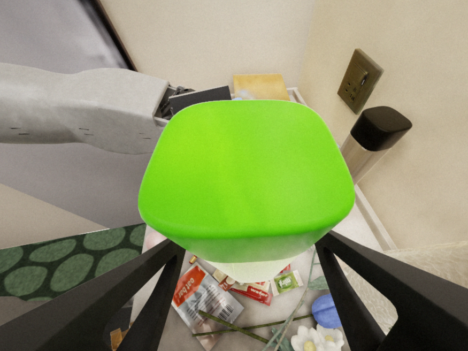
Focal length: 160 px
fingertip approach offset of the wall socket at pixel (360,68):
29.1 centimetres
gripper tip distance to the green candy packet at pixel (281,285):
22.8 centimetres
the bell flower stem at pixel (321,281) lateral side relative to the gripper:
right
the spot at (460,137) offset from gripper (L/R):
26.9 centimetres right
